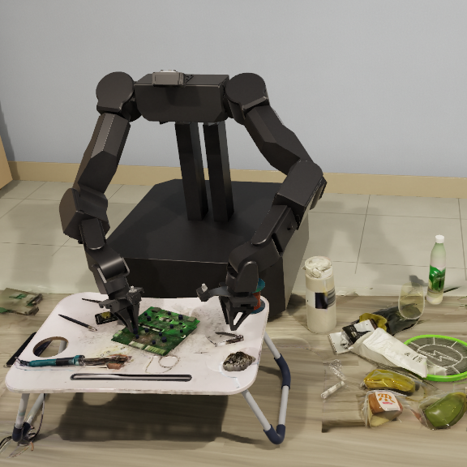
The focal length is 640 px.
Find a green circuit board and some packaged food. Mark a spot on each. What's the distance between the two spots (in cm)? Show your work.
Green circuit board: pixel (156, 340), depth ≈ 161.8 cm
Packaged food: pixel (395, 403), depth ≈ 166.6 cm
Difference across the image ≈ 63.8 cm
Depth difference = 166.6 - 161.8 = 4.8 cm
Straight-line distance = √(difference across the image² + depth difference²) = √(63.8² + 4.8²) = 64.0 cm
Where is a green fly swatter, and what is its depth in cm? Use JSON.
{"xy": [437, 349], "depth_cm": 192.6}
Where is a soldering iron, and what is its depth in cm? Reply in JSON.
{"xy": [81, 359], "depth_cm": 153.1}
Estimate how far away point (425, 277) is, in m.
2.307
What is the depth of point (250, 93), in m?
1.830
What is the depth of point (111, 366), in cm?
152.8
